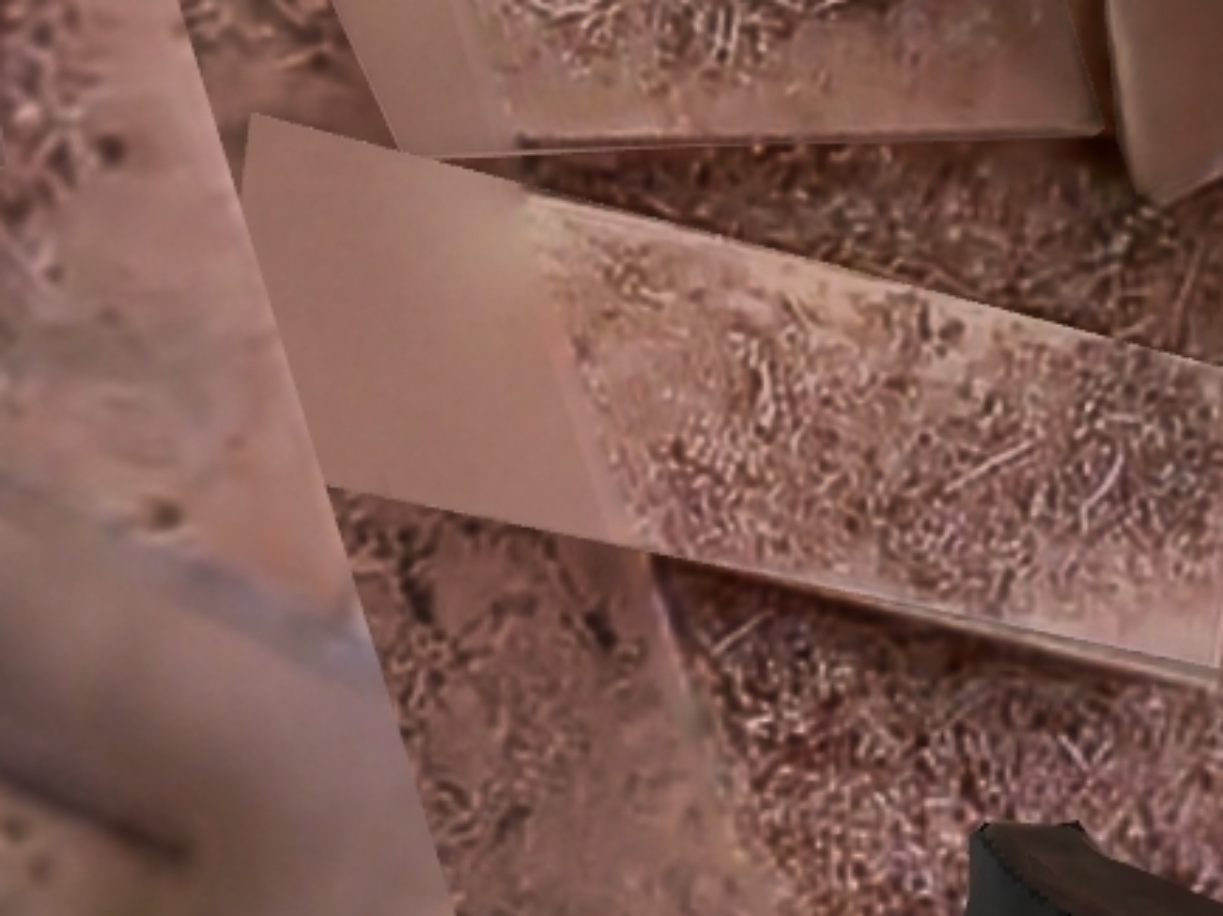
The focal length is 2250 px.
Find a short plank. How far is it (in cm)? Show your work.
Position in the image: (443, 280)
Endpoints: (692, 560), (774, 248)
Apparent size = sqrt((774 - 692)^2 + (560 - 248)^2) = 323 px
True size ≈ 15.2 cm
Distance from the camera = focal length * true size / apparent size = 2250 * 15.2 / 323 = 105.9 cm
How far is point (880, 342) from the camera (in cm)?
106.0
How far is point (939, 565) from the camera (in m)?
1.062
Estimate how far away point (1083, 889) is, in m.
0.092
